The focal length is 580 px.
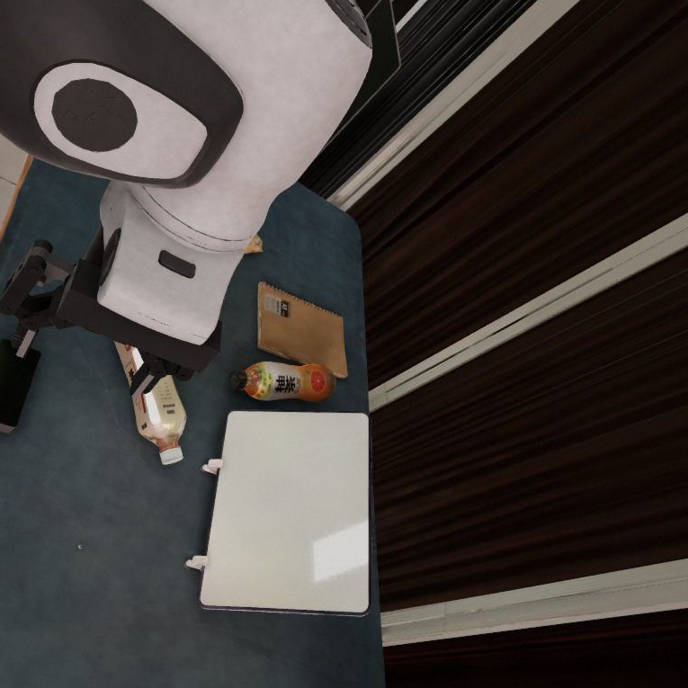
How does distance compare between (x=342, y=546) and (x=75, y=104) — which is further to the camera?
(x=342, y=546)

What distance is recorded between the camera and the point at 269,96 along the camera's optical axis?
0.27 meters

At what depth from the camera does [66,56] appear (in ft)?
0.70

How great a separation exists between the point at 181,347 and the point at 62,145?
133 mm

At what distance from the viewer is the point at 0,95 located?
0.735 feet

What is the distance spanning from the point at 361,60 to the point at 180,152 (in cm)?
9.5

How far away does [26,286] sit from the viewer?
38.0 centimetres

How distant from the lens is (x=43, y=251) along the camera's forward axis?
376mm

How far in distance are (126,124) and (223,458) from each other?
2.181 feet

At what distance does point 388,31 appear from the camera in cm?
159.4

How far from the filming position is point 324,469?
0.83 metres

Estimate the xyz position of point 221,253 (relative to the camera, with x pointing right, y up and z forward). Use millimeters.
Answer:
(-72, 52, 340)

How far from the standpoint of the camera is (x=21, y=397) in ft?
2.25

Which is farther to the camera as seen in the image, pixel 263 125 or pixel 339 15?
pixel 263 125

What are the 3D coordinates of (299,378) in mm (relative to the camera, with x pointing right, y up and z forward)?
(-78, -61, 989)

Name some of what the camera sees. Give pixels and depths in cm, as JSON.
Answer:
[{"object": "brown spiral notebook", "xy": [304, 322], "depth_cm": 114.4}, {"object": "white board", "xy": [322, 560], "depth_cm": 75.3}, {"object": "rectangular block", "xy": [2, 379], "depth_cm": 68.0}, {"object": "orange drink bottle", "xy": [283, 381], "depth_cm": 95.8}]

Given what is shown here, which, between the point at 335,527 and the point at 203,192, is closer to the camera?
the point at 203,192

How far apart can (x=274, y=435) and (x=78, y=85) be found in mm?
688
